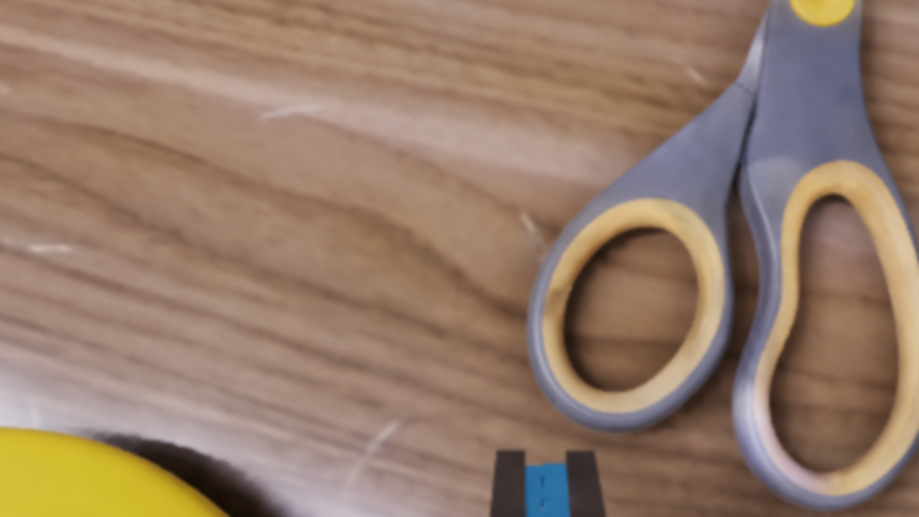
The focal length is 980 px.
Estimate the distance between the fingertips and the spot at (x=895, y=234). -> 11.4 cm.
